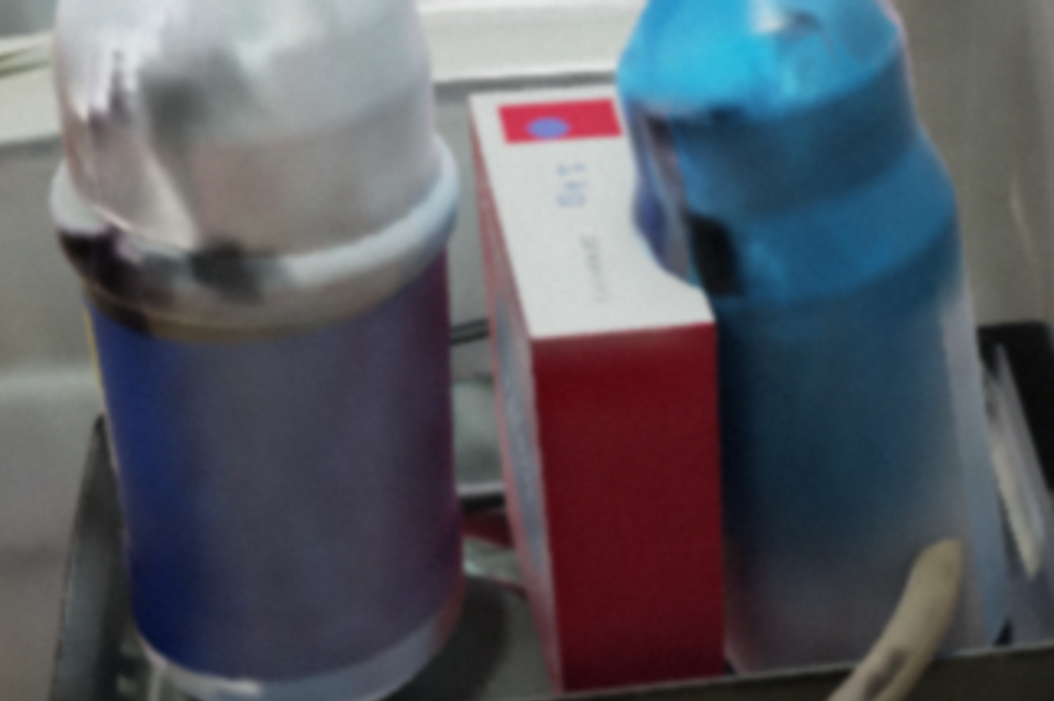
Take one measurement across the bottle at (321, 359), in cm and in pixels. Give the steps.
Physical span: about 10.0 cm
Endpoints: (94, 363), (449, 357)
Apparent span = sqrt((449 - 94)^2 + (363 - 357)^2) = 355 px
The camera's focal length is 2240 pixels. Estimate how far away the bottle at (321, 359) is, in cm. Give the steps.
Distance from the camera = focal length * physical span / apparent span = 2240 * 10.0 / 355 = 63.1 cm
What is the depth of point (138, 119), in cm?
56.6
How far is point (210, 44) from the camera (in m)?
0.557
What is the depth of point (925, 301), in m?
0.626
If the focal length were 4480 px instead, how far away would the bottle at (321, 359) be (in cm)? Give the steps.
Distance from the camera = focal length * physical span / apparent span = 4480 * 10.0 / 355 = 126.2 cm
